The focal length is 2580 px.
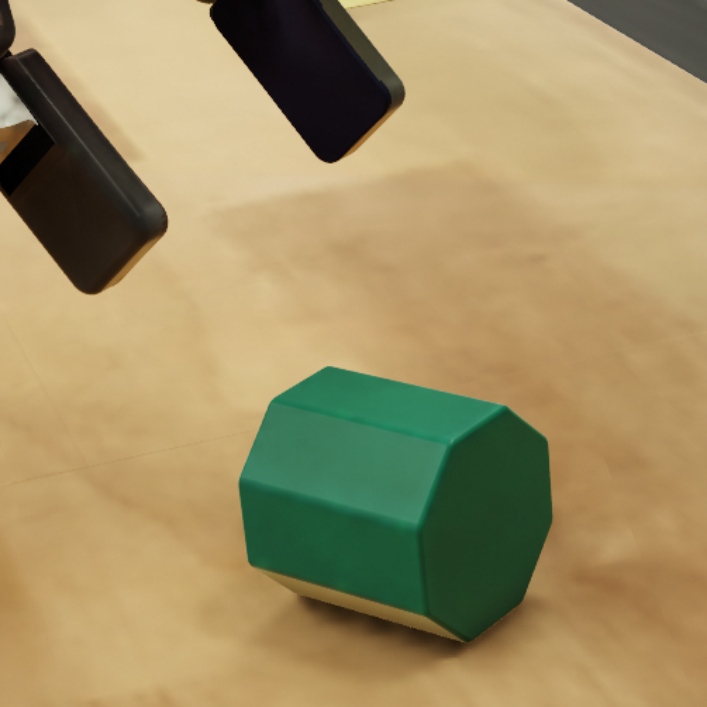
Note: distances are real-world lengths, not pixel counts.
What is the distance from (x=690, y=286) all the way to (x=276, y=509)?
164 millimetres

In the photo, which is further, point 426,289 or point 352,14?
point 352,14

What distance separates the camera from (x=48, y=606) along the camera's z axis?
451 mm

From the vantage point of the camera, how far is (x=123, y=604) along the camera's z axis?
1.472 ft

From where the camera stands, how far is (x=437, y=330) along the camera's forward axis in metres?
0.548

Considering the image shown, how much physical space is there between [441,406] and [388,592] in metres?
0.032

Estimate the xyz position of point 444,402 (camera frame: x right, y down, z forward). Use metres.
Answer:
(0.015, 0.008, 0.423)

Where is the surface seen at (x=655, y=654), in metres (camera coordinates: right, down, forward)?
(0.049, 0.049, 0.417)

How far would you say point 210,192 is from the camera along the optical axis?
643 mm

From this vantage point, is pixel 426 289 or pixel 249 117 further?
pixel 249 117

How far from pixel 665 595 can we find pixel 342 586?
0.056 metres

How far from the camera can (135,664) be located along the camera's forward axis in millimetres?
429

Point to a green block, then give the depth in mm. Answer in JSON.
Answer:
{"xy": [407, 534], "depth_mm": 407}

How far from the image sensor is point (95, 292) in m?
0.426

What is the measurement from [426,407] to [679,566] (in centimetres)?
5.6

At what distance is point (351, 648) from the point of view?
1.402 feet

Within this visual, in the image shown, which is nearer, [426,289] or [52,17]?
[426,289]

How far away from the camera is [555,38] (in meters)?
0.736
